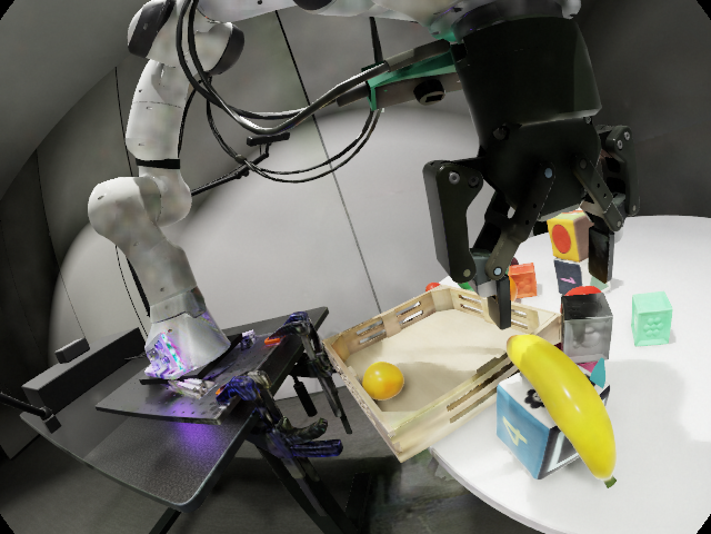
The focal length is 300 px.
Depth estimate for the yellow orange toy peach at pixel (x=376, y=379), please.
Approximately 373 millimetres.
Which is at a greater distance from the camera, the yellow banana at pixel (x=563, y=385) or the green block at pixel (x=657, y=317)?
The green block.
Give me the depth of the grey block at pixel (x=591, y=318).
Approximately 221 millimetres.
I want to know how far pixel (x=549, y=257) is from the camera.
Approximately 668 millimetres.
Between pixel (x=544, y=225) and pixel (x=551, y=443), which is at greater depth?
Pixel (x=544, y=225).
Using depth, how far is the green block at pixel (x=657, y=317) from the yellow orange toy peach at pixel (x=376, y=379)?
Approximately 391 millimetres.
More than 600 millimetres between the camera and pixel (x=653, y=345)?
No.
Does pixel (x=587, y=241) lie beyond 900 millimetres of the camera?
No.
